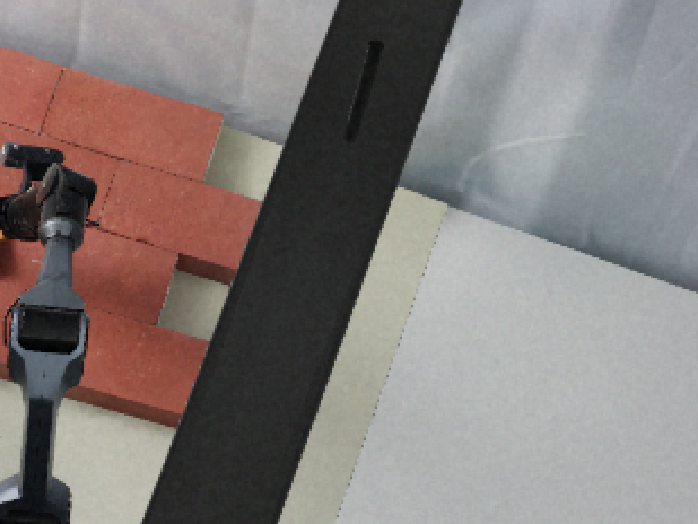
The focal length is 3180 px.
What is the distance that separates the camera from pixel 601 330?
454.7 cm

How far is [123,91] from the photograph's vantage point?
4.559m

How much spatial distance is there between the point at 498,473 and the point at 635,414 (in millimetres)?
226

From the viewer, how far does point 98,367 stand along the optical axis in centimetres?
435.1

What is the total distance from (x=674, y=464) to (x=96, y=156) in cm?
92.3

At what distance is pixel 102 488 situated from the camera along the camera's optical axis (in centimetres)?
432.1

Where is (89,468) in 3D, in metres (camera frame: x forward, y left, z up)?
(4.333, 0.353, -0.281)

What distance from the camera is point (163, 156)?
451.8 centimetres

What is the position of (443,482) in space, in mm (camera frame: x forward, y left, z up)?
(4399, -131, -305)

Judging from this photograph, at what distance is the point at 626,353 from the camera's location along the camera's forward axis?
178.55 inches

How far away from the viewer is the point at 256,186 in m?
4.576

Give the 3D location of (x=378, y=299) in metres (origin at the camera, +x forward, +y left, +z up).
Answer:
(4.519, -0.042, -0.053)

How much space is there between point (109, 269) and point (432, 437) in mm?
505

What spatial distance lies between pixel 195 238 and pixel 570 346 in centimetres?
55.6

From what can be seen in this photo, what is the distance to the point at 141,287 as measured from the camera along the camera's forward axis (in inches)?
173.89

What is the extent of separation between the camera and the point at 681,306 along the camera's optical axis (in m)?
4.584
